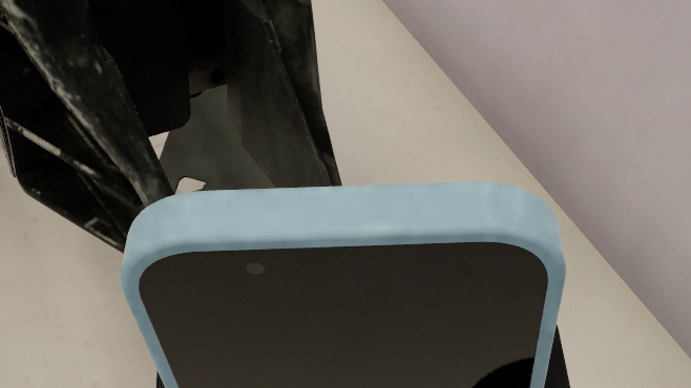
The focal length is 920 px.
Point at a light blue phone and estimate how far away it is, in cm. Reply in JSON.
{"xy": [299, 369], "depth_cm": 17.5}
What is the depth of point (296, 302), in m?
0.158
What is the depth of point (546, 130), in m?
0.579
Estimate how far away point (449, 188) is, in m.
0.149
